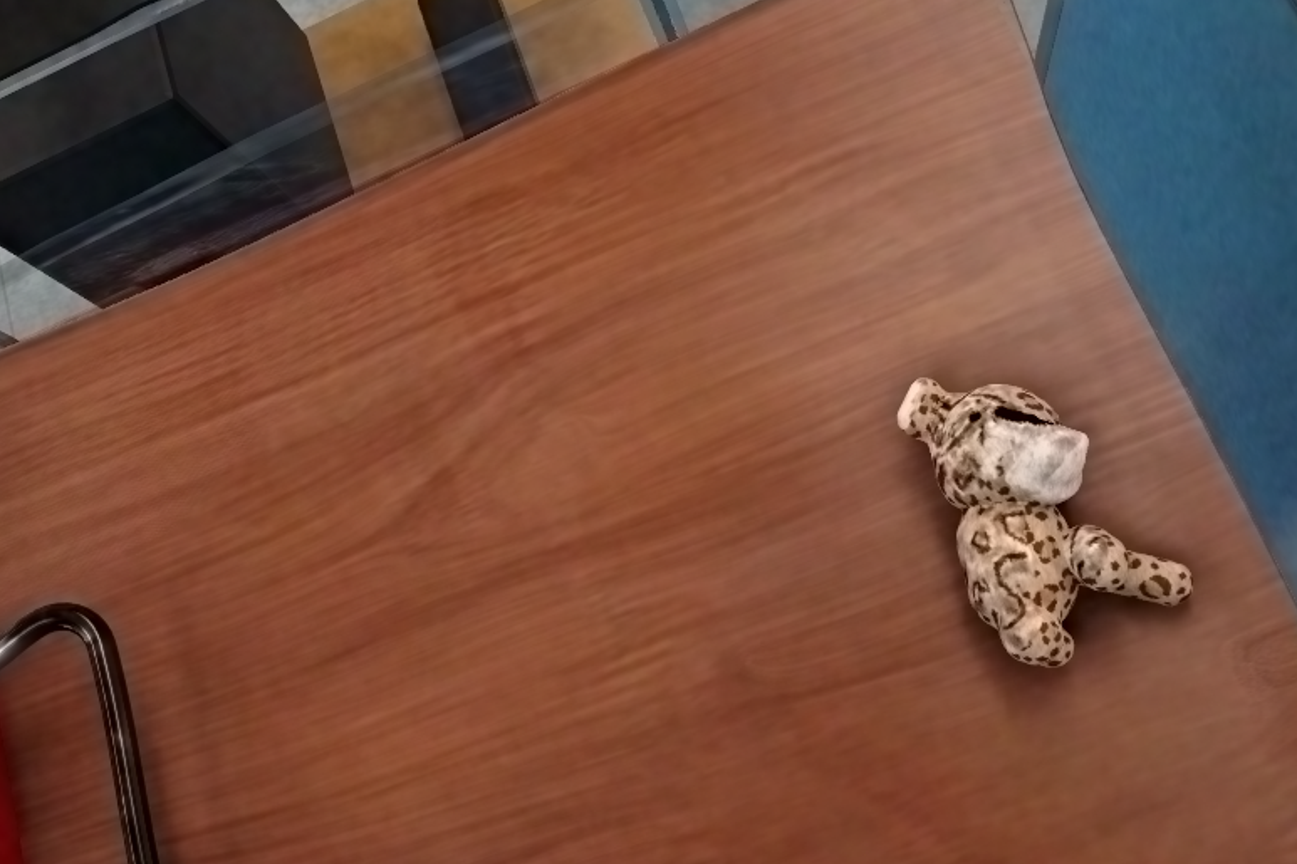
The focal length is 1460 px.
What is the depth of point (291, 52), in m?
1.113
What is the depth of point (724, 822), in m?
0.385
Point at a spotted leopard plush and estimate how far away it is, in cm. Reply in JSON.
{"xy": [1017, 579], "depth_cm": 35.7}
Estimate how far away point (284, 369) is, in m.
0.462
